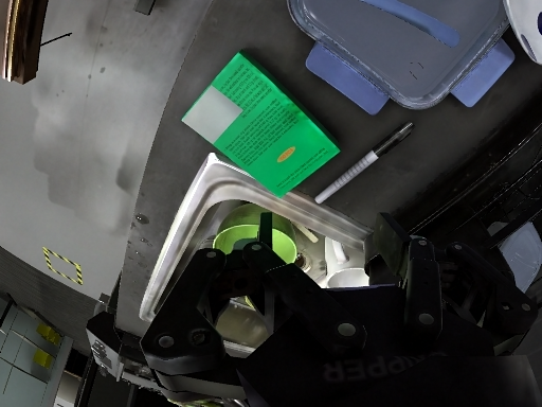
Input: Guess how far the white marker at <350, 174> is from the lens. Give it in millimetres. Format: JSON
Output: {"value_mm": 279}
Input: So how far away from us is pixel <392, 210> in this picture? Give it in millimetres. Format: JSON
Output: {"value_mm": 323}
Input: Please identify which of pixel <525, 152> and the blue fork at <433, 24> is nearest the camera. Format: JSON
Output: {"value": "blue fork at <433, 24>"}
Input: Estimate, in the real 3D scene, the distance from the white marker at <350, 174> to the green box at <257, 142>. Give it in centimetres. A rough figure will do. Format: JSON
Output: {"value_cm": 10}
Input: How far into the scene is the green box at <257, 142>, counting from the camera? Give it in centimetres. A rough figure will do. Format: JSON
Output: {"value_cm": 25}
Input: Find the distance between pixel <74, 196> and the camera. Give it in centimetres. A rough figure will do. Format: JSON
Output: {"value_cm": 155}
